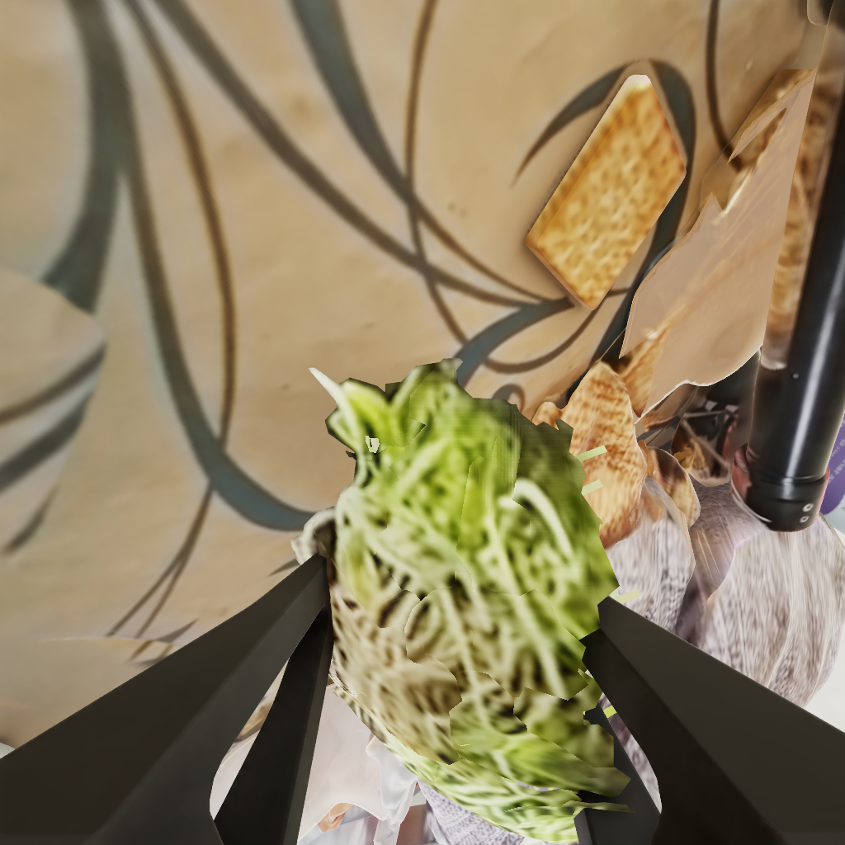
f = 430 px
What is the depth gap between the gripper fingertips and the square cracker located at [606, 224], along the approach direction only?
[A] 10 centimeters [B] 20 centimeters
A
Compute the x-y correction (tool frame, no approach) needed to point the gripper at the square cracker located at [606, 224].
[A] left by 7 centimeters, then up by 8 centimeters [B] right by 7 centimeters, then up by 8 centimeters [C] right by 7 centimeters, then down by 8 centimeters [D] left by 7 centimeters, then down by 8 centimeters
B
